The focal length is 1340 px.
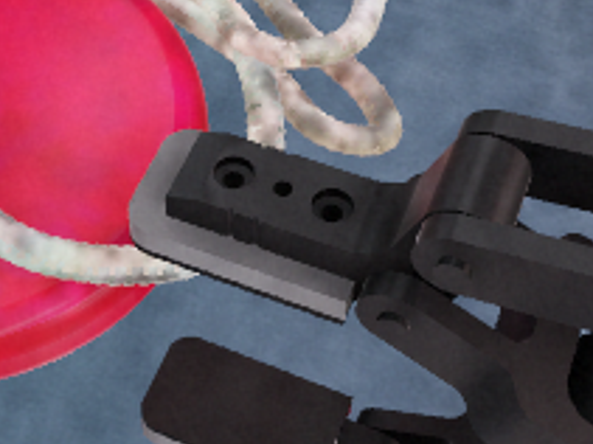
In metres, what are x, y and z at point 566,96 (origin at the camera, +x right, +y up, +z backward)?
(0.136, 0.064, -0.700)

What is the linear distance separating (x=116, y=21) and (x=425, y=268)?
0.09 metres

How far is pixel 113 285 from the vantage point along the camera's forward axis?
223mm

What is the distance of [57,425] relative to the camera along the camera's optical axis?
22.82 inches

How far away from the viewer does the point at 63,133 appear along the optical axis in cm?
23.7

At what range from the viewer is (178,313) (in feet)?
2.02

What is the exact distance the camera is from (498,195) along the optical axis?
18.5 centimetres

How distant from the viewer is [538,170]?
0.19 meters

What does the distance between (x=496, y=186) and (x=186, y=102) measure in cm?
7.6

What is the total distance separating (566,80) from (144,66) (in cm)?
49.1

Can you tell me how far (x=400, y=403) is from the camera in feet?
1.97

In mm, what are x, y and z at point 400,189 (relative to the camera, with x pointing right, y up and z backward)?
(15, 5, -204)

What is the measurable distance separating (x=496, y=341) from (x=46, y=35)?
104mm

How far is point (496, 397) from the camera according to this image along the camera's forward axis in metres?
0.20
